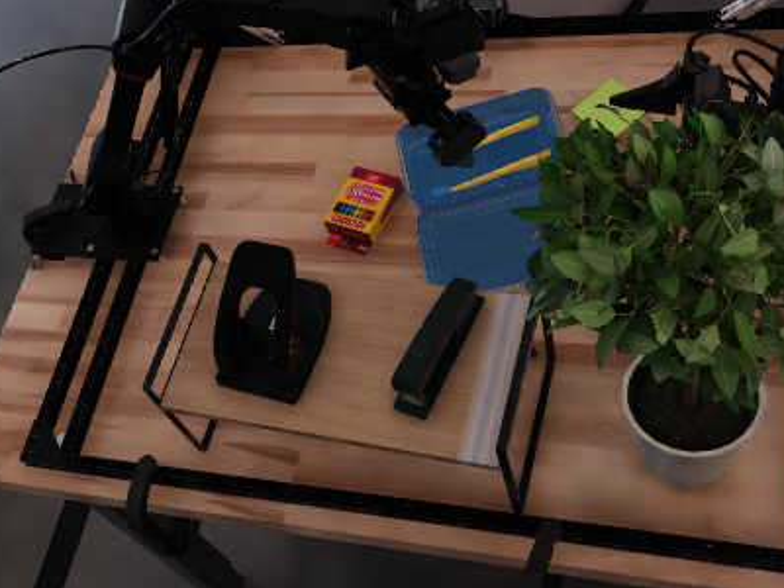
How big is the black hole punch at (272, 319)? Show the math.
Physical span ≈ 17.2 cm
Edges: (252, 395), (291, 248)
Apparent span = √((291 - 252)² + (395 - 248)²) = 152 px
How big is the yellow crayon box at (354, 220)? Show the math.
Physical span ≈ 12.0 cm
Edges: (339, 248), (382, 172)
Apparent span = √((382 - 339)² + (248 - 172)²) = 87 px
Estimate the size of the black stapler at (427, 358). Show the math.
Physical span ≈ 15.8 cm
Edges: (401, 413), (467, 280)
Apparent span = √((467 - 401)² + (413 - 280)²) = 148 px
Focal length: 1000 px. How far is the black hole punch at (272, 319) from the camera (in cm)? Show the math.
Depth = focal length × physical span / apparent span = 1000 × 17.2 / 152 = 113.2 cm
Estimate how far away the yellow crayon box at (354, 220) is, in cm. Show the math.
Depth = focal length × physical span / apparent span = 1000 × 12.0 / 87 = 137.9 cm
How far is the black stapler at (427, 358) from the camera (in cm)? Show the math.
Depth = focal length × physical span / apparent span = 1000 × 15.8 / 148 = 106.8 cm
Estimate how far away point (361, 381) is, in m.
1.08
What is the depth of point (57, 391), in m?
1.35
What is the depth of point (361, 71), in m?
1.51
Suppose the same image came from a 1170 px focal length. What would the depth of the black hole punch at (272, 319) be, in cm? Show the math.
Depth = focal length × physical span / apparent span = 1170 × 17.2 / 152 = 132.4 cm
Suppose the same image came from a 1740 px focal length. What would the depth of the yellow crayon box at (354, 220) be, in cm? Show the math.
Depth = focal length × physical span / apparent span = 1740 × 12.0 / 87 = 240.0 cm
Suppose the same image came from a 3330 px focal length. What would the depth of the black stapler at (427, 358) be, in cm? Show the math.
Depth = focal length × physical span / apparent span = 3330 × 15.8 / 148 = 355.5 cm
